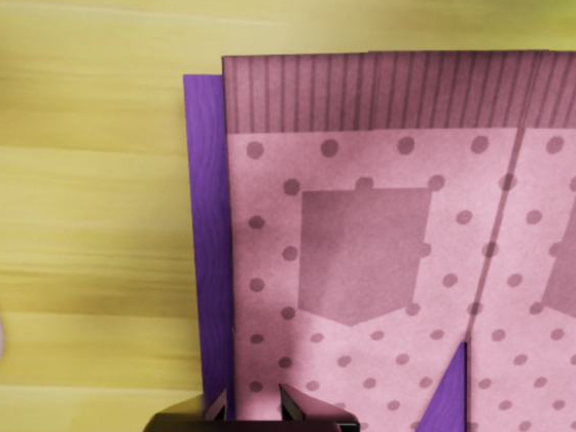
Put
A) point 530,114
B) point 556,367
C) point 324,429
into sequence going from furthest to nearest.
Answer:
1. point 556,367
2. point 530,114
3. point 324,429

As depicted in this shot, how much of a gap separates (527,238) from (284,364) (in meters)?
0.151

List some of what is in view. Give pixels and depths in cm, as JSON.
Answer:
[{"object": "short trousers", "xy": [379, 181], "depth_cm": 16.7}]

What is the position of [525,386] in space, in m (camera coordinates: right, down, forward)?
(0.149, 0.114, 0.207)

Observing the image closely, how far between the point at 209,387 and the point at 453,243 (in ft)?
0.548

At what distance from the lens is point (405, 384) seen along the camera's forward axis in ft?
0.640

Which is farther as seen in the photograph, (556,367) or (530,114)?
(556,367)

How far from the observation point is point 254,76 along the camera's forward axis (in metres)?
0.150

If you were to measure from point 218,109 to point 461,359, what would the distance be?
207 millimetres

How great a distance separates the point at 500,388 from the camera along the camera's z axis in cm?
20.5

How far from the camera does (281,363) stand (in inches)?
7.10

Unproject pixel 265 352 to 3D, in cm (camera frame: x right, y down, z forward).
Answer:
(-1.6, 8.5, 17.7)

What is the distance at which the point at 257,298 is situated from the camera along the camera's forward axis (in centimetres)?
17.0

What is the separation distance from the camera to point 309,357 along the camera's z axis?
18.2cm

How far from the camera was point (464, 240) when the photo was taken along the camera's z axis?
181mm

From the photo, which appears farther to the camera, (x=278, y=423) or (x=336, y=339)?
(x=336, y=339)

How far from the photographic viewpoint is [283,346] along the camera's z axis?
0.178 metres

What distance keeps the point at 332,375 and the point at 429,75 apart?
0.551 feet
